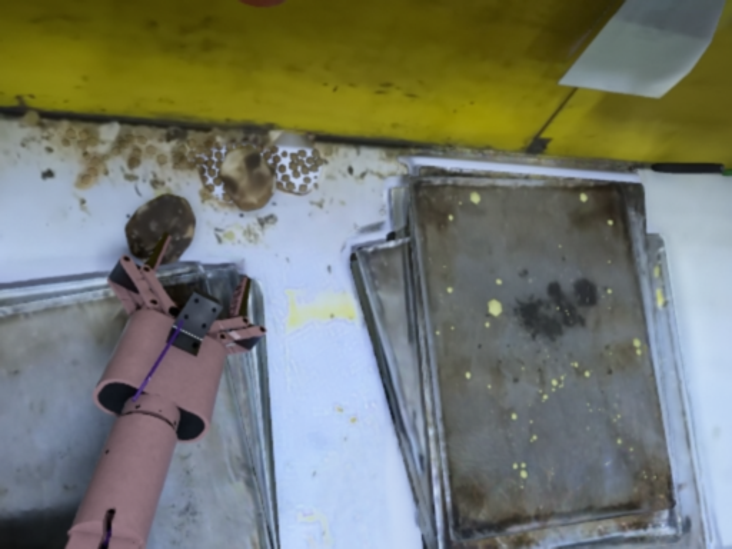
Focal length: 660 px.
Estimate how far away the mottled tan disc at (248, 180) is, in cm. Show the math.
True size ≈ 7.6 cm
Edges: (224, 155), (268, 200)
Size in pixels = sqrt((268 - 224)^2 + (200 - 155)^2) = 63 px
Distance from the camera = focal length * true size / size in pixels = 660 * 7.6 / 63 = 79.6 cm
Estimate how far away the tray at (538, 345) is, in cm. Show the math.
True size ≈ 43.2 cm
Edges: (522, 178), (563, 526)
Size in pixels = sqrt((563 - 522)^2 + (526 - 178)^2) = 350 px
Distance from the camera = focal length * true size / size in pixels = 660 * 43.2 / 350 = 81.5 cm
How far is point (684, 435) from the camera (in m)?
0.880
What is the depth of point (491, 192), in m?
0.851
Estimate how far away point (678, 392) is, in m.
0.892
